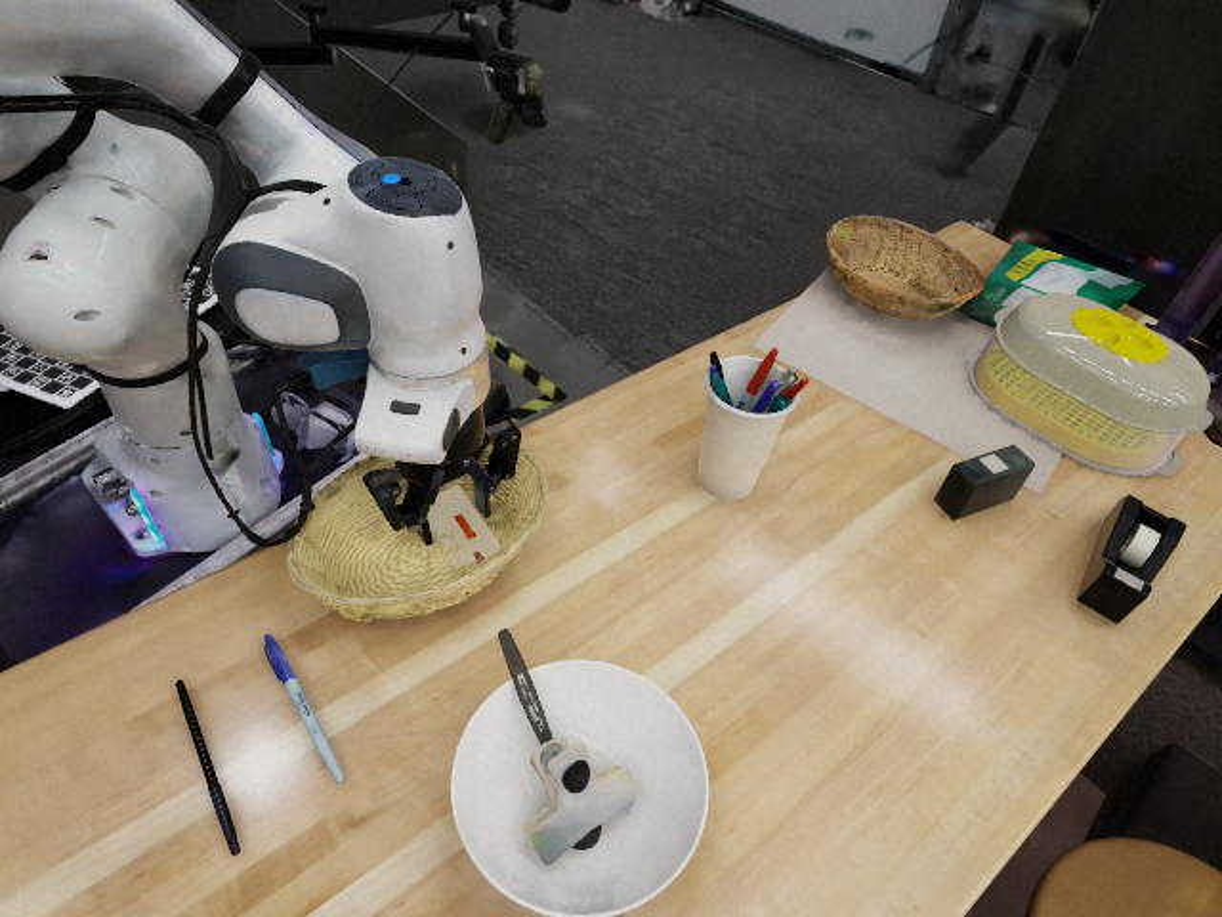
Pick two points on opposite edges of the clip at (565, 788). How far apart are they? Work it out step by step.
True size ≈ 6.6 cm
Opposite edges: (537, 749), (593, 827)
Apparent size = sqrt((593 - 537)^2 + (827 - 749)^2) = 96 px
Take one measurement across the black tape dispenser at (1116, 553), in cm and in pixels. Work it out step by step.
True size ≈ 6.9 cm
Opposite edges: (1096, 542), (1155, 576)
Apparent size = sqrt((1155 - 1096)^2 + (576 - 542)^2) = 68 px
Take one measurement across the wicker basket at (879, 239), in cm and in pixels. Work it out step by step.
True size ≈ 21.3 cm
Opposite edges: (827, 239), (968, 299)
Apparent size = sqrt((968 - 827)^2 + (299 - 239)^2) = 153 px
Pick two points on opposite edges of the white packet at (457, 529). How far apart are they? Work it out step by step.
True size ≈ 4.7 cm
Opposite edges: (439, 542), (479, 515)
Apparent size = sqrt((479 - 439)^2 + (542 - 515)^2) = 48 px
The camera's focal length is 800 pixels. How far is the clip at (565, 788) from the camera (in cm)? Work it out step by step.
Depth = focal length * true size / apparent size = 800 * 6.6 / 96 = 55.0 cm
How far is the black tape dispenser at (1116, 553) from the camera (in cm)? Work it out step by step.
Depth = focal length * true size / apparent size = 800 * 6.9 / 68 = 81.2 cm
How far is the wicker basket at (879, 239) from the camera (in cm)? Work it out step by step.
Depth = focal length * true size / apparent size = 800 * 21.3 / 153 = 111.4 cm
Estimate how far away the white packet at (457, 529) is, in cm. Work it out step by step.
Depth = focal length * true size / apparent size = 800 * 4.7 / 48 = 78.3 cm
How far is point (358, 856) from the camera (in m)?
0.56
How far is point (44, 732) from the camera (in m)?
0.60
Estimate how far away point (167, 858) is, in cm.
54.9
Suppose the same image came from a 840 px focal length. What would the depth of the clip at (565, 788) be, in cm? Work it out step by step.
Depth = focal length * true size / apparent size = 840 * 6.6 / 96 = 57.8 cm
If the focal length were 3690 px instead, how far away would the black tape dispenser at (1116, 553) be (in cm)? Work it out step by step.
Depth = focal length * true size / apparent size = 3690 * 6.9 / 68 = 374.4 cm
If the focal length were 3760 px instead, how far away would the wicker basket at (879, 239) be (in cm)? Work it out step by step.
Depth = focal length * true size / apparent size = 3760 * 21.3 / 153 = 523.5 cm
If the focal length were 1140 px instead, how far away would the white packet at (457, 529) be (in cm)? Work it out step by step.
Depth = focal length * true size / apparent size = 1140 * 4.7 / 48 = 111.6 cm
